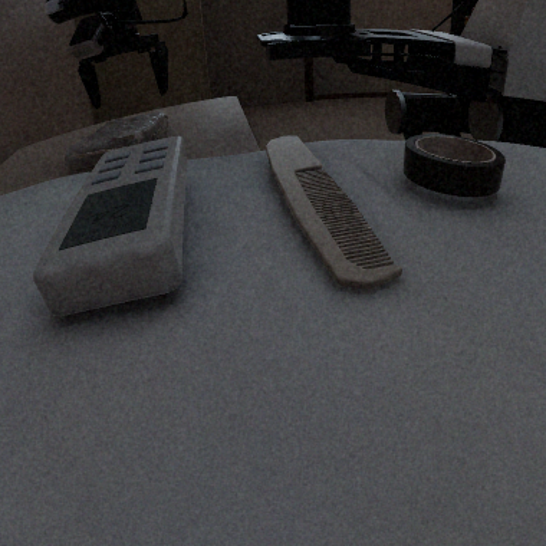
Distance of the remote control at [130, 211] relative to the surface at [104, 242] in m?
0.020

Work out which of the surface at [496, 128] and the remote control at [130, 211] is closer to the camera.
remote control at [130, 211]

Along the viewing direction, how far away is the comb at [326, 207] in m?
0.167

